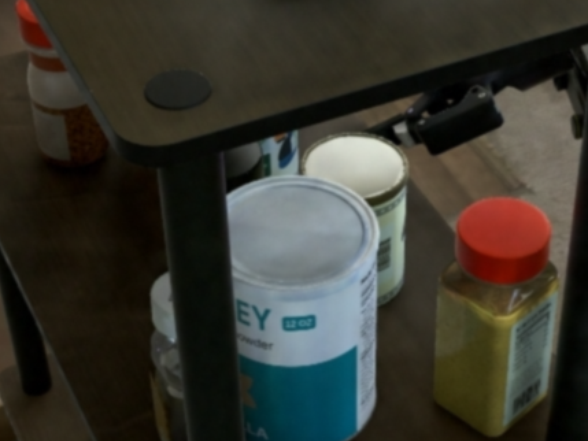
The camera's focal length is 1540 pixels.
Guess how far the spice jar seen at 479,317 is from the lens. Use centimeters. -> ~90.0 centimetres.
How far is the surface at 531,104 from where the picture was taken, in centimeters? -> ~296.3 centimetres.
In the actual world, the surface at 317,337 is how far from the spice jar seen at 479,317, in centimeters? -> ~9.6 centimetres.
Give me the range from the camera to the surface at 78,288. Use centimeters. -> ~107.4 centimetres.
